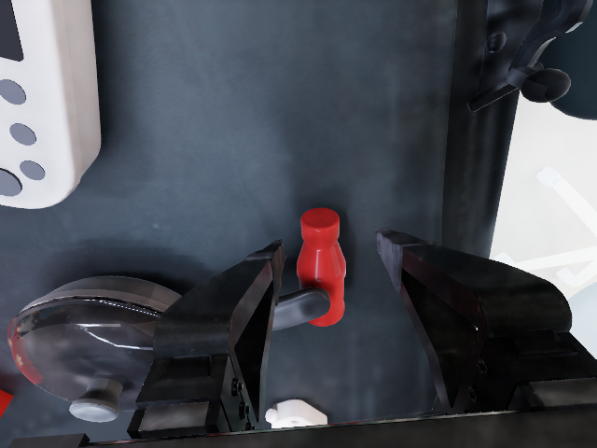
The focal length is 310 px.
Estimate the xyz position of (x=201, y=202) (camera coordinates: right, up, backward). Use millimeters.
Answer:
(-53, 12, -166)

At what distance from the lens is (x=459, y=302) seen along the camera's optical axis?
84mm

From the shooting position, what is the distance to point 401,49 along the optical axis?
127 millimetres

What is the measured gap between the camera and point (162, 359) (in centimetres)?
7.7

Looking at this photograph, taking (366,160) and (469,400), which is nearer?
(469,400)

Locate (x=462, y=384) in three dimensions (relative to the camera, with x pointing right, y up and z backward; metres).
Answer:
(0.047, -0.046, -0.089)

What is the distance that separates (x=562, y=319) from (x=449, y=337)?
1.60 inches

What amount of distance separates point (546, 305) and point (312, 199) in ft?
0.371

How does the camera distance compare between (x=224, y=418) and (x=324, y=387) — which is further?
(x=324, y=387)

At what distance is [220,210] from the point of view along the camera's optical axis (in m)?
0.170

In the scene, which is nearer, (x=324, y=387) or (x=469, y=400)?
(x=469, y=400)

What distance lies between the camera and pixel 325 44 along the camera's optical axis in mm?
125

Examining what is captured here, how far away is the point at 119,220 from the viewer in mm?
171

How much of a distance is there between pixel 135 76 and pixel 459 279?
143mm

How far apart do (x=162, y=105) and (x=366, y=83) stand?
90 millimetres

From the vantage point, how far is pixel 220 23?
11.9 cm

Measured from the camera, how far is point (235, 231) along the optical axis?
179 millimetres
